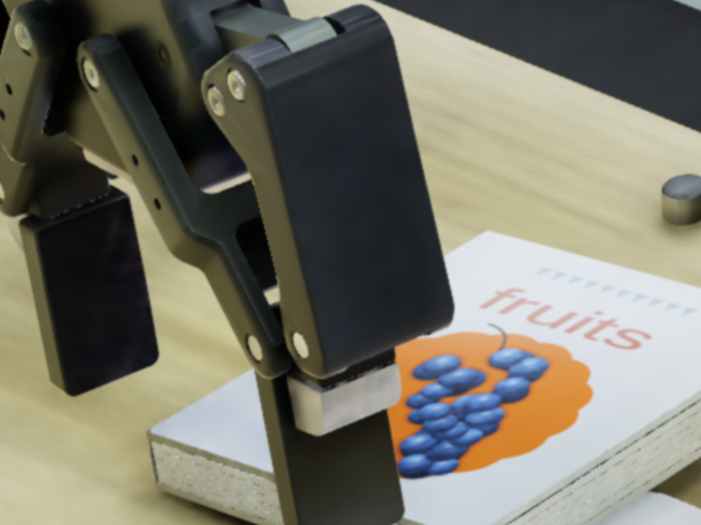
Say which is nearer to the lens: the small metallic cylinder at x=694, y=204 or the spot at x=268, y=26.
spot at x=268, y=26
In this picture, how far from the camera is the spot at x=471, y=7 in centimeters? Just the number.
264.2
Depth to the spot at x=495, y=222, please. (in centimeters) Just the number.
100.4
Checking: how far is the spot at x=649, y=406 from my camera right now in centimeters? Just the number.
89.5
